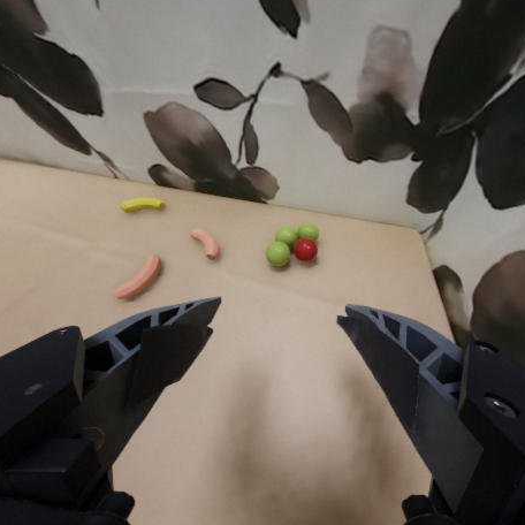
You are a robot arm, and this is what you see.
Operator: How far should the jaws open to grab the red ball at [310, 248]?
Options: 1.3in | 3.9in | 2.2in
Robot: 1.3in
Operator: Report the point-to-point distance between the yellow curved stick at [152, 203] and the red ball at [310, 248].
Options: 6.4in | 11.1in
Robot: 11.1in
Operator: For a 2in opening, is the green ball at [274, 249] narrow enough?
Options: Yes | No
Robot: Yes
